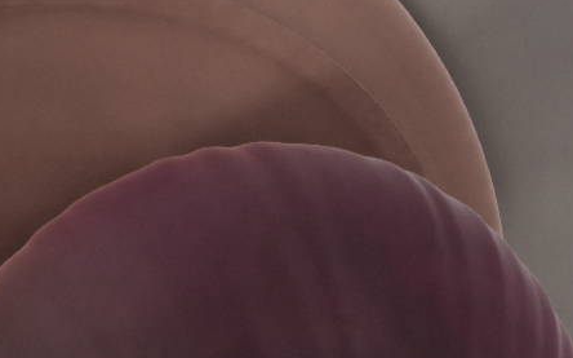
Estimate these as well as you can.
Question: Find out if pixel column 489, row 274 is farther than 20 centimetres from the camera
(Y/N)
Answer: N

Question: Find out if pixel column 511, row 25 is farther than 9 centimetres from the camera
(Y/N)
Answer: Y

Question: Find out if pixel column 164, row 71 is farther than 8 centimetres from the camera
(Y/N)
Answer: Y

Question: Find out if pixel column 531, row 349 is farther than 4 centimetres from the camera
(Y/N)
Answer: Y

